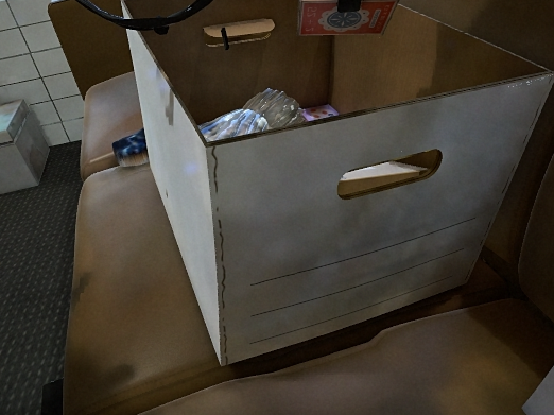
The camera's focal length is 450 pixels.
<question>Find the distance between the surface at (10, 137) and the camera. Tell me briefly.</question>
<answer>1.667 m.</answer>
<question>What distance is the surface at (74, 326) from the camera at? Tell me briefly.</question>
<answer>Looks like 0.554 m.</answer>
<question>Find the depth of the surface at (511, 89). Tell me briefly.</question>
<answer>Depth: 0.388 m.</answer>
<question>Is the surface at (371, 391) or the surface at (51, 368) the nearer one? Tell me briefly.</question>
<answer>Should be the surface at (371, 391).</answer>
